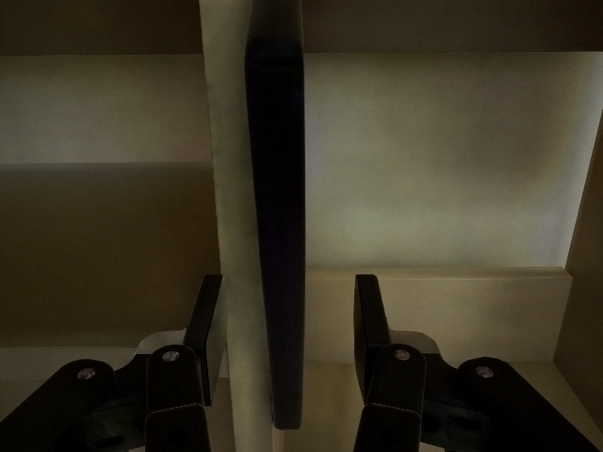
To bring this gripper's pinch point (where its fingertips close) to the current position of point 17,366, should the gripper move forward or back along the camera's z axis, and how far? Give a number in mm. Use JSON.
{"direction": "forward", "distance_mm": 39}

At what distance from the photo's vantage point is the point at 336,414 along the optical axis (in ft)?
1.45

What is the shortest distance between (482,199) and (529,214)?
49 millimetres

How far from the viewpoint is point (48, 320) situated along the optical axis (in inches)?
8.91

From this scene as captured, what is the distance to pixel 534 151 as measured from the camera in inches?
18.36

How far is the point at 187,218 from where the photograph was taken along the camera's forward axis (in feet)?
1.07

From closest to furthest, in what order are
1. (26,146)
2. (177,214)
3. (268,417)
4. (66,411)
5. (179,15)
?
(66,411), (268,417), (177,214), (179,15), (26,146)

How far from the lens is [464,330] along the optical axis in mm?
487

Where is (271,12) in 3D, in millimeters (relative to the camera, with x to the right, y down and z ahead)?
(-7, -49, 120)

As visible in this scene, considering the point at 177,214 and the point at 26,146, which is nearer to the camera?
the point at 177,214

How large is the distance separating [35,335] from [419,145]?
1.142 ft

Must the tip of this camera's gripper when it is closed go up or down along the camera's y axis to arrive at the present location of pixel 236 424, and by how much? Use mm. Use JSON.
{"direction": "down", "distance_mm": 61}

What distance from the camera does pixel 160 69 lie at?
432mm

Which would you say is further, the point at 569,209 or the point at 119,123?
the point at 569,209

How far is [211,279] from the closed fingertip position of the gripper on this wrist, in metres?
0.03

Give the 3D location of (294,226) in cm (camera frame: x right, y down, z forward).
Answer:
(-0.2, 0.0, 13.9)

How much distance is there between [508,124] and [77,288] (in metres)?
0.37

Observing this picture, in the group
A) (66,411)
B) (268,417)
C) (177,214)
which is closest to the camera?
(66,411)

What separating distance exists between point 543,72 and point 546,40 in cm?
6.3

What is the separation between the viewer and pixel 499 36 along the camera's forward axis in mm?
378

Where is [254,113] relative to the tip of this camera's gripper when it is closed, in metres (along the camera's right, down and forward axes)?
(-0.007, -0.049, -0.059)

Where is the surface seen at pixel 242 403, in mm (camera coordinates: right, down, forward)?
(-25, 75, 219)

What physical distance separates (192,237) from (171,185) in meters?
0.09

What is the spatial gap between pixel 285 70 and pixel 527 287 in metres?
0.42

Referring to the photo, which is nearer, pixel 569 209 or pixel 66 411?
pixel 66 411

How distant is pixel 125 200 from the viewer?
0.36 meters

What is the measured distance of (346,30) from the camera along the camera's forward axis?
14.77 inches
